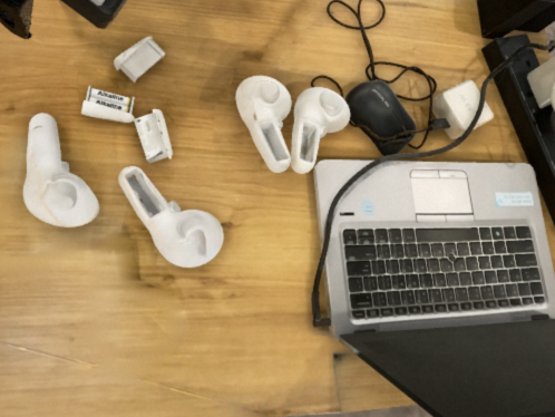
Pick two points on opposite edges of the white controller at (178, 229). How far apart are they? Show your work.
True size ≈ 10.9 cm
Edge pixels: (127, 197), (216, 254)
Size in the image = √((216 - 127)² + (254 - 197)²) = 106 px
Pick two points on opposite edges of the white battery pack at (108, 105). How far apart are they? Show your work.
True size ≈ 4.9 cm
Edge pixels: (86, 100), (131, 111)
Size in the image = √((131 - 86)² + (111 - 100)²) = 46 px
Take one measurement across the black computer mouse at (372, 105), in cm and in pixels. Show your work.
True size ≈ 8.1 cm
Edge pixels: (357, 84), (393, 136)
Size in the image = √((393 - 357)² + (136 - 84)²) = 63 px
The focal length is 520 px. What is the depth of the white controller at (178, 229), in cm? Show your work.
Depth = focal length × true size / size in the image = 520 × 10.9 / 106 = 53.5 cm
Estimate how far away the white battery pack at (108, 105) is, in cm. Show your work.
Depth = focal length × true size / size in the image = 520 × 4.9 / 46 = 55.4 cm
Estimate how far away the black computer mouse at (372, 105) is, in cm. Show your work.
Depth = focal length × true size / size in the image = 520 × 8.1 / 63 = 66.9 cm
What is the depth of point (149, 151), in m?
0.568
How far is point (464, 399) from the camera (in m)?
0.415
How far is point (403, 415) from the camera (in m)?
0.795
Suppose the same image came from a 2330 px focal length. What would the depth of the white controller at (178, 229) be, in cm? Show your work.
Depth = focal length × true size / size in the image = 2330 × 10.9 / 106 = 239.6 cm
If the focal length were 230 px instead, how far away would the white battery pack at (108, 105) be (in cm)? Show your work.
Depth = focal length × true size / size in the image = 230 × 4.9 / 46 = 24.5 cm
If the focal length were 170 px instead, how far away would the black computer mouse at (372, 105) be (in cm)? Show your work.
Depth = focal length × true size / size in the image = 170 × 8.1 / 63 = 21.9 cm
